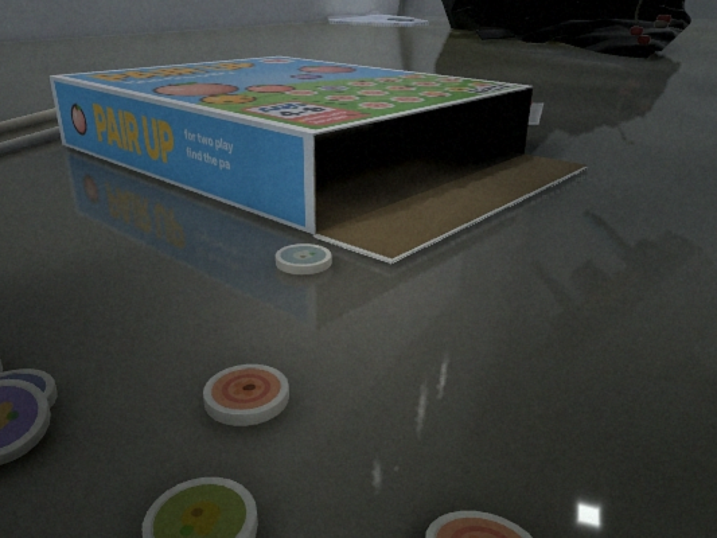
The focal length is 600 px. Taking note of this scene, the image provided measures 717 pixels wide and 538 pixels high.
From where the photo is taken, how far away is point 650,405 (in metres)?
0.126

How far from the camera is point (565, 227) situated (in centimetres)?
21.9

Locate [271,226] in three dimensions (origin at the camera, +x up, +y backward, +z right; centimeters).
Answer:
(1.5, -21.6, -3.1)

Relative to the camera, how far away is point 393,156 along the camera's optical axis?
0.298m

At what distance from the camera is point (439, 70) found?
0.636 meters

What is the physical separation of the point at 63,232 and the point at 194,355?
3.86 inches

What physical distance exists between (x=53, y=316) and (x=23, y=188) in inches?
4.75

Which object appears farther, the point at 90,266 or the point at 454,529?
the point at 90,266

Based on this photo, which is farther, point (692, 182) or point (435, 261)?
point (692, 182)

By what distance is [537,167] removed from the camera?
0.283m

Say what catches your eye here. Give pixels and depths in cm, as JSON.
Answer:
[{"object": "round token", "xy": [12, 421], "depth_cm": 11.0}, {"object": "colourful game box", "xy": [400, 141], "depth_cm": 32.7}]

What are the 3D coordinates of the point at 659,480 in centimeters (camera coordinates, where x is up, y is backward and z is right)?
(-3.7, -10.6, 5.3)

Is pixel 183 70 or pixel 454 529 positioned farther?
pixel 183 70

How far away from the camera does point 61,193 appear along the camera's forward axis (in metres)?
0.246

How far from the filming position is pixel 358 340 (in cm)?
14.7

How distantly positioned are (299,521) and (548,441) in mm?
50

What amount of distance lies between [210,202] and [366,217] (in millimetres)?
65

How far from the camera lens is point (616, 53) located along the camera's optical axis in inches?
32.45
